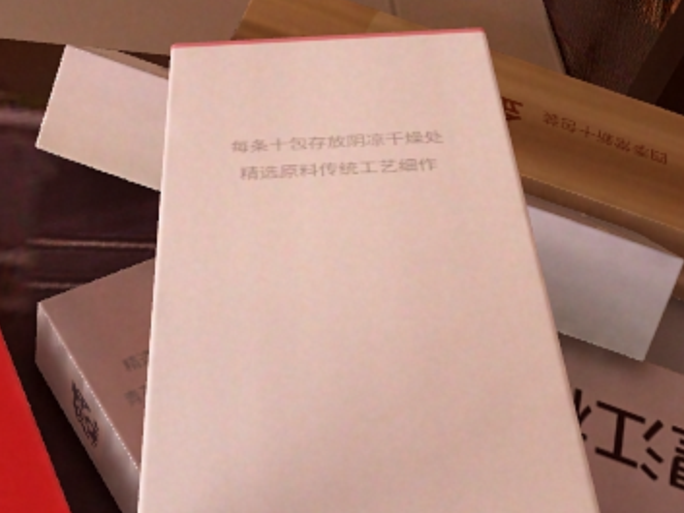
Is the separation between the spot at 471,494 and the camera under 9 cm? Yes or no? no
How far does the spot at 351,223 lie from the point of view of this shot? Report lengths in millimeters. 263 mm
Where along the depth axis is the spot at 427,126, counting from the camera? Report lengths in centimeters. 28.5 cm
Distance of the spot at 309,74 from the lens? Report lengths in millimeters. 300 mm
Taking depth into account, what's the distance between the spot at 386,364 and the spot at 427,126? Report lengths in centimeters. 7.6 cm
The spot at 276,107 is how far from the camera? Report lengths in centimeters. 29.1 cm
